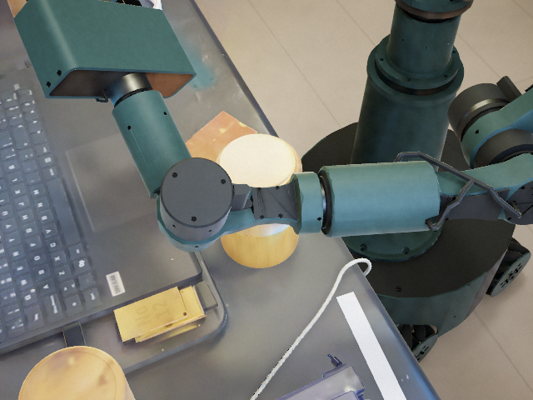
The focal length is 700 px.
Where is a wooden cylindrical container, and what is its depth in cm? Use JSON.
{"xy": [276, 249], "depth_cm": 72.4}
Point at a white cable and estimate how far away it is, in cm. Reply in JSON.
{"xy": [287, 352], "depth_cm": 68.8}
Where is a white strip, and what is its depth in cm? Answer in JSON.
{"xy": [374, 351], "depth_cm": 69.1}
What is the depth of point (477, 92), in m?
0.66
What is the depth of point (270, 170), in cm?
66.3
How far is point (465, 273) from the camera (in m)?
1.39
